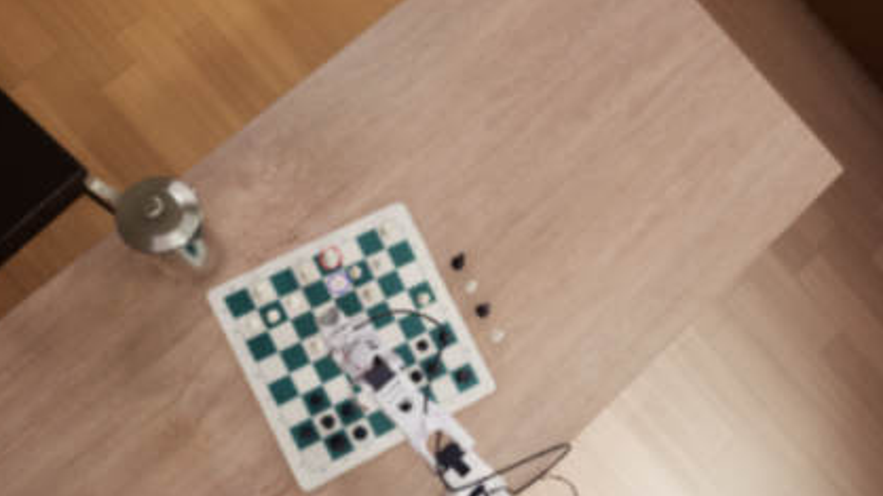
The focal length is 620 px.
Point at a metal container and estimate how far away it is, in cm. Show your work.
Pixel: (178, 264)
Edge pixels: (153, 263), (214, 226)
Size in the image = √((214 − 153)² + (263 − 226)²) = 71 px
Actual size ≈ 9.6 cm
Depth = focal length × actual size / size in the image = 620 × 9.6 / 71 = 83.8 cm
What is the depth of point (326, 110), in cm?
104.6
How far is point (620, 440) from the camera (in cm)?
183.0
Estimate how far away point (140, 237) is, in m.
0.780
